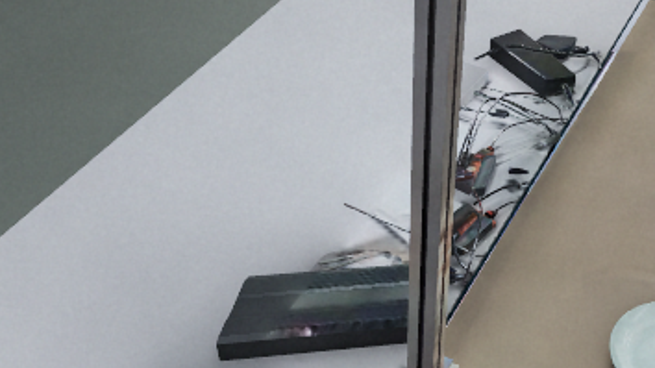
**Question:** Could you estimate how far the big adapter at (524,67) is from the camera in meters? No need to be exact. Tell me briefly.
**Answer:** Its depth is about 1.8 m.

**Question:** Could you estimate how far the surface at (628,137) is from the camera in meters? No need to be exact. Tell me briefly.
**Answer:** Its depth is about 1.6 m.

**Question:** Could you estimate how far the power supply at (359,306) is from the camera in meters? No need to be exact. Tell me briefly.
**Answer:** Its depth is about 1.3 m.

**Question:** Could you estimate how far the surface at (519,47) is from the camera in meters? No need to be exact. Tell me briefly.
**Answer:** Its depth is about 1.8 m.

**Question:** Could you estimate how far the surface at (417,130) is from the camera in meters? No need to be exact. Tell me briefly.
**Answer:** Its depth is about 0.9 m.

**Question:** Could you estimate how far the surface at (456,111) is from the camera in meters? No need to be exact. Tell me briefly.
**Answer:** Its depth is about 0.9 m.

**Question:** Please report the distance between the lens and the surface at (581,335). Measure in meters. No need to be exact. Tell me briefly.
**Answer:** Maybe 1.3 m.

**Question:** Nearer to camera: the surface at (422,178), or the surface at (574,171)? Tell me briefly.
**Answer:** the surface at (422,178)

